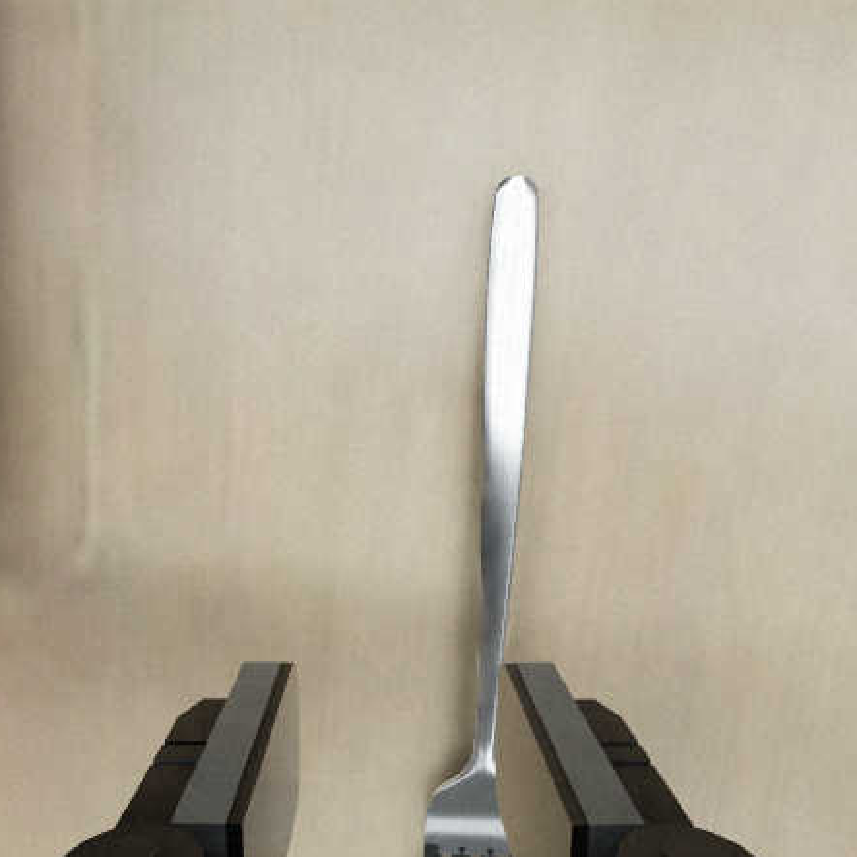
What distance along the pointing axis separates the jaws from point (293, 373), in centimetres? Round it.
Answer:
6 cm
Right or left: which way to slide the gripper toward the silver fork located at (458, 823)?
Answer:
Right
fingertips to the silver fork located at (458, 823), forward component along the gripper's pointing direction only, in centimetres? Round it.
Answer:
6 cm
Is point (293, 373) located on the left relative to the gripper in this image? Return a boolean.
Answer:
True
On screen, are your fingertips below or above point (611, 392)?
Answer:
Below
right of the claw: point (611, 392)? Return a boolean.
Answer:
True
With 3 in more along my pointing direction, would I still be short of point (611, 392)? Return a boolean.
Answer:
False
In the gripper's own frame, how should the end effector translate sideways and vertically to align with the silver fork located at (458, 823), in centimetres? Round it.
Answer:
Right by 1 cm; down by 5 cm
